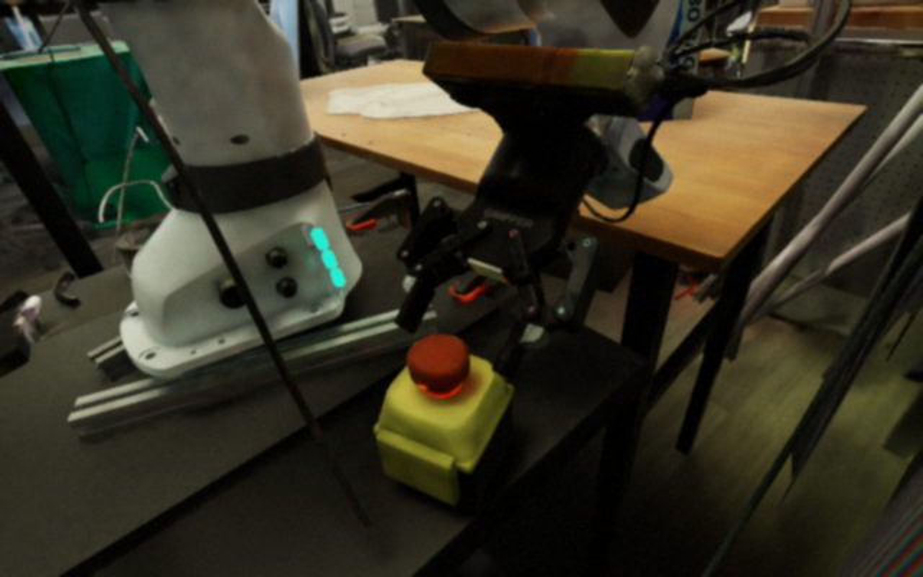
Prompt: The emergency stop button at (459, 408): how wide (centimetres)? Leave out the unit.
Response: 10.1

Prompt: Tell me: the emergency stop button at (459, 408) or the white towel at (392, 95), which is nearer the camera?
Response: emergency stop button

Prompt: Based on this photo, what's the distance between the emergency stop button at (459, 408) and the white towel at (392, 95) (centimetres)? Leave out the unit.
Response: 87.5

